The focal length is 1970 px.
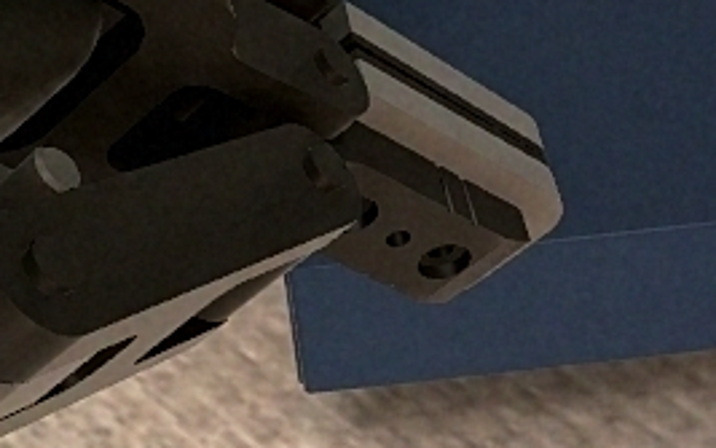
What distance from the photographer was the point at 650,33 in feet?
0.99

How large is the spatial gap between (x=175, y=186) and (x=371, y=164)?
0.04 meters

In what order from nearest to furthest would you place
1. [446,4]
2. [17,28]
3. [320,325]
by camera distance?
[17,28], [446,4], [320,325]

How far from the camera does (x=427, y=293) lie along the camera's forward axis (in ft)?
0.78

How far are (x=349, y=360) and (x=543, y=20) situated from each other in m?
0.08

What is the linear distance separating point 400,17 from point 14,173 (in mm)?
139

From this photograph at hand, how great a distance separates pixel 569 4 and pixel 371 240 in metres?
0.08

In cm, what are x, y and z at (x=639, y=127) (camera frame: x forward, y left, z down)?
(31.4, -4.4, -1.5)

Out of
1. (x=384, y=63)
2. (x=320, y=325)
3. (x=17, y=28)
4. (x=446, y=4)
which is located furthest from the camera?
(x=320, y=325)

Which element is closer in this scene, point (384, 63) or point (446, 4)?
point (384, 63)

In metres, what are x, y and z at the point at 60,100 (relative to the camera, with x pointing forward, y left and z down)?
(0.199, 0.030, -0.013)

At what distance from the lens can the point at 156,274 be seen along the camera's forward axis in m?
0.17

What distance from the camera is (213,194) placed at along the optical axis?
0.18m

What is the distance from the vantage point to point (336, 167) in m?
0.20

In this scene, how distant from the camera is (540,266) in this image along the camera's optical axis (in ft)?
1.09

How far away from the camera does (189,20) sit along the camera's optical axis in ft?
0.63

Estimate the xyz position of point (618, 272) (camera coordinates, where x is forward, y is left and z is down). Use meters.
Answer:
(0.334, -0.044, 0.008)

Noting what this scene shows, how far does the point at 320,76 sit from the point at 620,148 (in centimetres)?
11.7

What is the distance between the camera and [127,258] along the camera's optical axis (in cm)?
16.3

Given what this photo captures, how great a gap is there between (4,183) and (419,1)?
0.14 m

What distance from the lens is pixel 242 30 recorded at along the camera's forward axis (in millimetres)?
201
